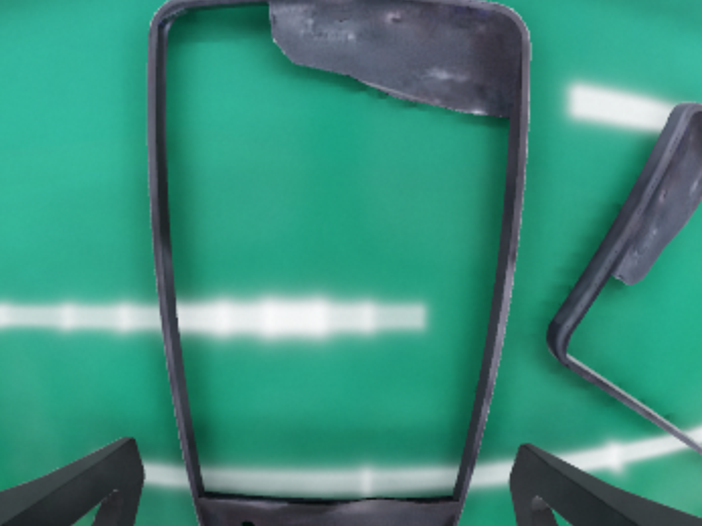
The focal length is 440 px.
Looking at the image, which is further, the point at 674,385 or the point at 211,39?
the point at 674,385

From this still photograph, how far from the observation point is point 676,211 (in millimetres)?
92

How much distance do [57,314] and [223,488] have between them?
6.8cm

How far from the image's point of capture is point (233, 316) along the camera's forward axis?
0.325 ft

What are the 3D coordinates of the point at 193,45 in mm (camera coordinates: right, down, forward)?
(-33, -47, 82)

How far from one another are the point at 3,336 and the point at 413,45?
0.130 m

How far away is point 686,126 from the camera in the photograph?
0.084m

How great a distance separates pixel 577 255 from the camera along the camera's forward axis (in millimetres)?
98

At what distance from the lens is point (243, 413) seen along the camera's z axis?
0.348ft

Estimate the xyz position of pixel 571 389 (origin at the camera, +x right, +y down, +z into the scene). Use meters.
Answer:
(0.062, 0.034, 0.109)

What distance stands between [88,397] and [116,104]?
79mm

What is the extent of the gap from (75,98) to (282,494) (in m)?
0.119

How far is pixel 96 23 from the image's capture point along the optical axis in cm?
7.9

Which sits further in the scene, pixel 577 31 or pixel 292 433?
pixel 292 433

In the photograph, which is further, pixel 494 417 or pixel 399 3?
pixel 494 417

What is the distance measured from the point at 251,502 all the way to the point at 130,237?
0.252 ft

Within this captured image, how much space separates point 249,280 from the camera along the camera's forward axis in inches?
3.81

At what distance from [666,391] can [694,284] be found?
0.117 ft

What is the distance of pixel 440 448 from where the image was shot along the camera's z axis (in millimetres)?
112

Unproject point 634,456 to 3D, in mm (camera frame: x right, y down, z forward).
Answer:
(97, 63, 118)

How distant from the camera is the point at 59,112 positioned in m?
0.084
